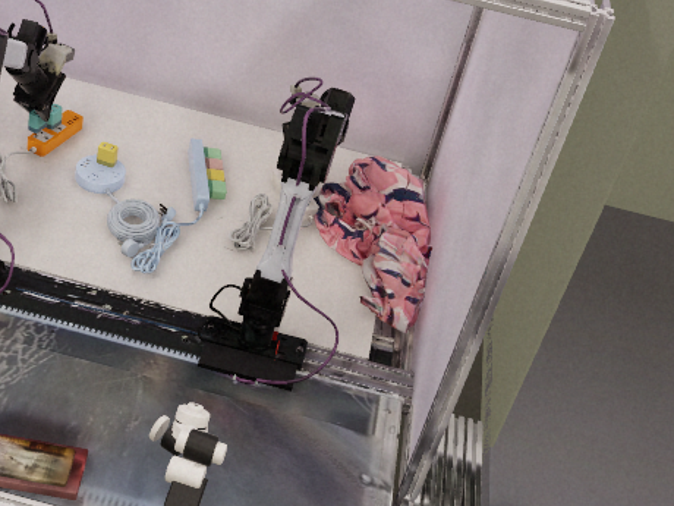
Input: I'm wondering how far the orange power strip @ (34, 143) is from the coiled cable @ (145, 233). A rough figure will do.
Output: 0.4 m
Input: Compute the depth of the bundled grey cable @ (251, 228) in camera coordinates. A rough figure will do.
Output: 2.3 m
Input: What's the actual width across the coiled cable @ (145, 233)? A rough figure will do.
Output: 0.1 m
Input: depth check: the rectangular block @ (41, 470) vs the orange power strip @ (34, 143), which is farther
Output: the orange power strip
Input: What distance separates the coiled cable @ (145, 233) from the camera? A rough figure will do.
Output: 2.3 m
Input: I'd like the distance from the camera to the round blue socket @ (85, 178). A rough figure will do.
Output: 2.4 m
